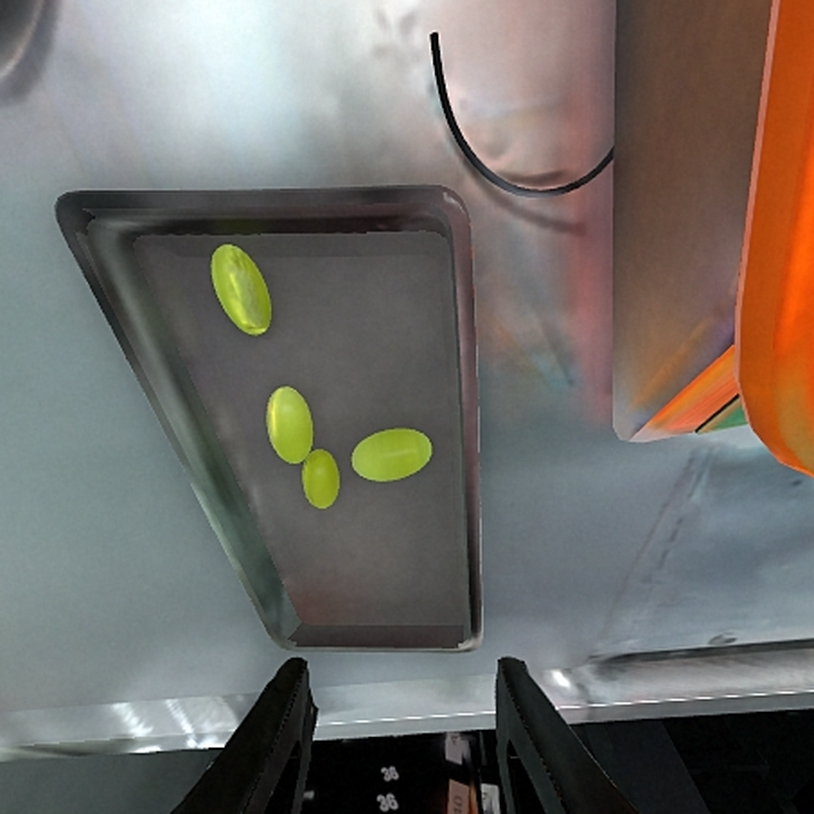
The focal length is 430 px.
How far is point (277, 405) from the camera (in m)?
0.160
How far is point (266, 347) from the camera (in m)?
0.164
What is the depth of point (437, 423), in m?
0.178
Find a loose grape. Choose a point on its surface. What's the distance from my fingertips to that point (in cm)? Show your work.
Where the fingertips would meet: at (402, 677), depth ≈ 9.3 cm
Loose grape: at (247, 290), depth ≈ 14.1 cm
Ahead = object depth - fingertip depth = 14.1 - 9.3 = 4.8 cm
Right of the fingertips ≈ -5.0 cm
Down from the fingertips ≈ -10.3 cm
Distance = √(ahead² + right² + down²) = √(4.8² + (-5.0)² + (-10.3)²) = 12.4 cm
